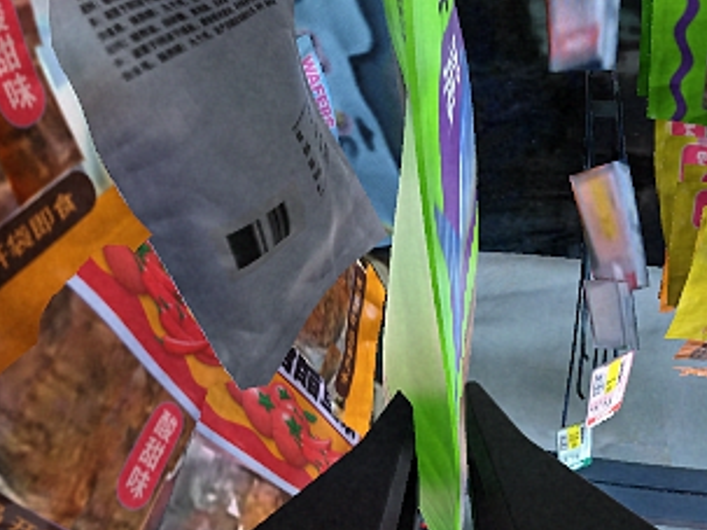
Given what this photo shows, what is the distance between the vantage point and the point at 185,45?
0.172 metres

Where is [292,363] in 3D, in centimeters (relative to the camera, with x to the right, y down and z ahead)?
(-3.3, 5.2, 26.6)

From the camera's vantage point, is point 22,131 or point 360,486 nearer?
point 360,486

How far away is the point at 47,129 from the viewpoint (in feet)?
0.462

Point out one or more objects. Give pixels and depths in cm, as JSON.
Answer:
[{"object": "grey snack packet", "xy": [215, 187], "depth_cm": 19.2}, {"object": "orange packet", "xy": [115, 444], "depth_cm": 15.8}]

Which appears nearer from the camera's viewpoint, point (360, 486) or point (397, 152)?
point (360, 486)

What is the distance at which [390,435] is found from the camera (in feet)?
0.266

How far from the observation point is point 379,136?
305mm

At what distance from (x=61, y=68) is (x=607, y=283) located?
0.329 m

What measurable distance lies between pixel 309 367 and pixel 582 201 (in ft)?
0.625

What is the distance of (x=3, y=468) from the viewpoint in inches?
4.78

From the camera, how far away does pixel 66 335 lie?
0.143 meters

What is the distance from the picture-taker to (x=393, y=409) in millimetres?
94

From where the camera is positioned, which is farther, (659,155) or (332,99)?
(659,155)

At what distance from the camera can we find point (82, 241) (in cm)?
15.4

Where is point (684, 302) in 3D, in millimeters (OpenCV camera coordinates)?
(277, 26, 356)

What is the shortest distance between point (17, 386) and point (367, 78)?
23.9cm

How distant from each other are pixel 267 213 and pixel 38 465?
134 millimetres
